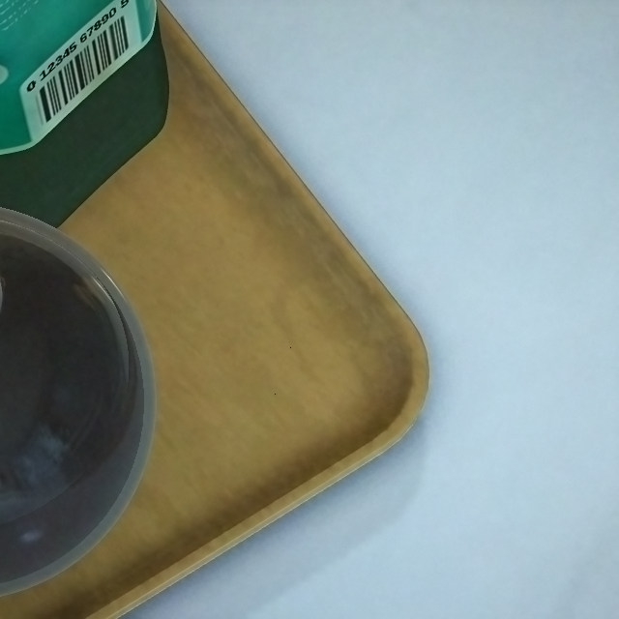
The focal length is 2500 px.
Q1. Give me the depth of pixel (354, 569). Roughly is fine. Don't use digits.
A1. Sixty-one centimetres.

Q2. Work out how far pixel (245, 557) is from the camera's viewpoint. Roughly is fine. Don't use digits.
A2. Sixty-one centimetres.

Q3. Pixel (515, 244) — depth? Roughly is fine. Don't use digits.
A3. Sixty-five centimetres.

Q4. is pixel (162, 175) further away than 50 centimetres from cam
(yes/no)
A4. Yes.

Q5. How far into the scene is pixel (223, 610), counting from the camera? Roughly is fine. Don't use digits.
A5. Sixty centimetres.

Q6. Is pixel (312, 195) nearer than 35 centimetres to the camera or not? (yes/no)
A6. No.

